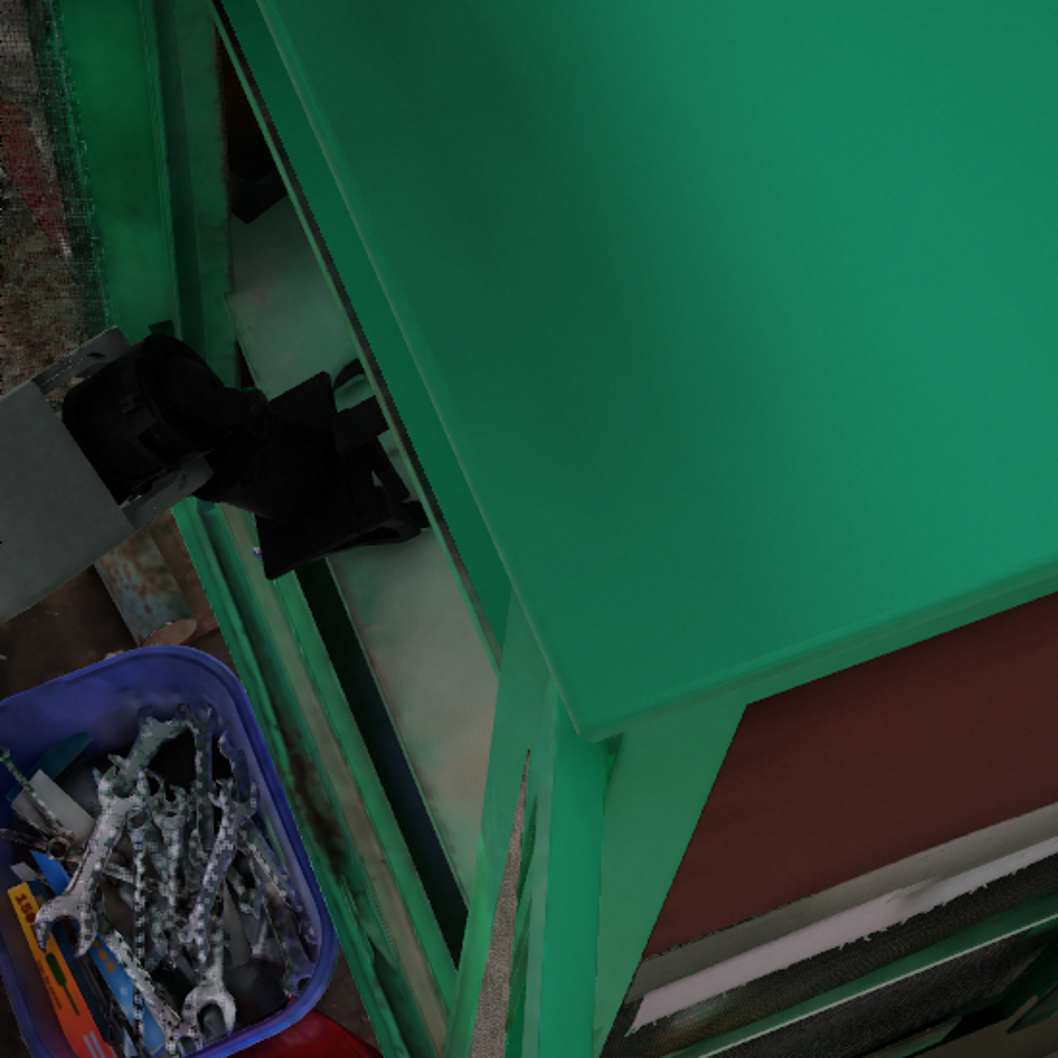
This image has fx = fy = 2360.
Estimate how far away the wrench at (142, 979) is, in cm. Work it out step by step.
True span ≈ 11.6 cm
Edges: (92, 904), (181, 1037)
Span in pixels = √((181 - 92)² + (1037 - 904)²) = 160 px
Depth = focal length × true span / span in pixels = 2360 × 11.6 / 160 = 171.1 cm
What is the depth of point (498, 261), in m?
0.701
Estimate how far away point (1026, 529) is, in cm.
68.3
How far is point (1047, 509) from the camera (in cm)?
68.6
